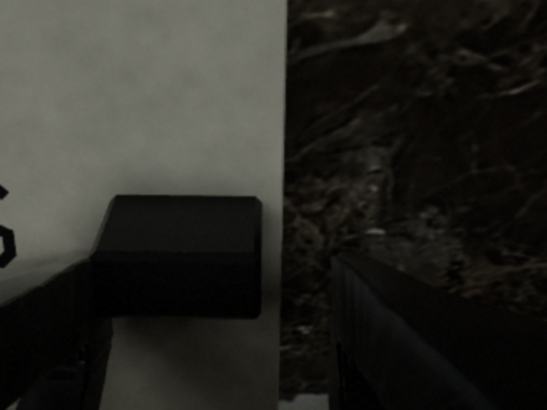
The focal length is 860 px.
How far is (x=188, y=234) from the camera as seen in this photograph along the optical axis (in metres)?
0.11

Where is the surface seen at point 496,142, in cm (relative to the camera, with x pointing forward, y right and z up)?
(19.3, 5.0, 1.4)

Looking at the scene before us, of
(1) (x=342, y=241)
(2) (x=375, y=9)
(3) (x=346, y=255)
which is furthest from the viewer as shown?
(1) (x=342, y=241)

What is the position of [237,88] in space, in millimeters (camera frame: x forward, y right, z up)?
(116, -5, 16)

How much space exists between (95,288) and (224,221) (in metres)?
0.02

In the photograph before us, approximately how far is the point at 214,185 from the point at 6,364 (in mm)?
53

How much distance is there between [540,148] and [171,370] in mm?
103

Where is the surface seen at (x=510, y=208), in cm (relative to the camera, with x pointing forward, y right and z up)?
(20.0, 5.5, -0.1)

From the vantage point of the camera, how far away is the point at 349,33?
18.3 cm

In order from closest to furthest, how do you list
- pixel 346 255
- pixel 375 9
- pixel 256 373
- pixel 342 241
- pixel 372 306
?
pixel 372 306
pixel 346 255
pixel 256 373
pixel 375 9
pixel 342 241

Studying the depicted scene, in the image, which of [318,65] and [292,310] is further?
[292,310]

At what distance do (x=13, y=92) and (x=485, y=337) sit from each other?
7.8 cm

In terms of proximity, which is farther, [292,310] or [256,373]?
[292,310]

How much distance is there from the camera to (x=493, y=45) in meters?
0.18

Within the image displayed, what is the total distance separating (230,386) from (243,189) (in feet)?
0.11

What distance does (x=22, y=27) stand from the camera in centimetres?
11.2

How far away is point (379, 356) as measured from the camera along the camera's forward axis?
0.08 meters

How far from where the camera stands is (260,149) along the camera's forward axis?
12.0 cm

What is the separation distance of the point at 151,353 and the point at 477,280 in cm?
10.1

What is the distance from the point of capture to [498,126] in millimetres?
192

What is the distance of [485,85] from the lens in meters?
0.19

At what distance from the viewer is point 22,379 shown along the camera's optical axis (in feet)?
0.26

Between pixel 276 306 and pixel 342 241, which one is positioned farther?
pixel 342 241
